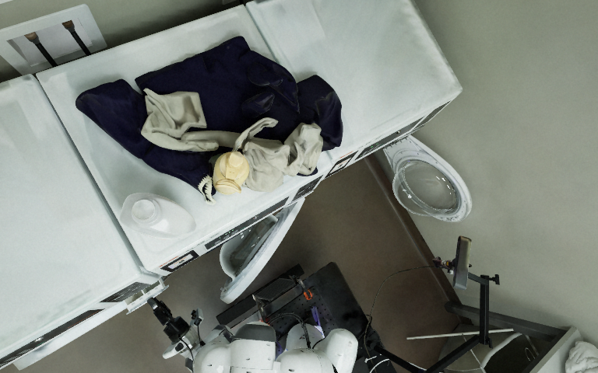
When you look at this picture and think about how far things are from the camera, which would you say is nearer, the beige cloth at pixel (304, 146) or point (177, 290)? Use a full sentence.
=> Looking at the beige cloth at pixel (304, 146) and point (177, 290), what sits nearer the lens is the beige cloth at pixel (304, 146).
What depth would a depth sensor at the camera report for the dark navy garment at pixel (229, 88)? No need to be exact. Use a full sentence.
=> Measured from the camera, the dark navy garment at pixel (229, 88) is 1.0 metres away.
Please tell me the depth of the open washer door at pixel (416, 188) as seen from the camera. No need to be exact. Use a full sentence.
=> The distance from the camera to the open washer door at pixel (416, 188) comes out to 1.9 metres.
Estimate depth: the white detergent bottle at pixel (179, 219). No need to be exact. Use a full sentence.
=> In this image, the depth of the white detergent bottle at pixel (179, 219) is roughly 0.8 metres.
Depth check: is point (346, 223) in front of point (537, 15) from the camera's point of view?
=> Nope.
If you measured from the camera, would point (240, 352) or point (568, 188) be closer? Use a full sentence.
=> Comparing point (240, 352) and point (568, 188), the smaller distance from the camera belongs to point (240, 352).
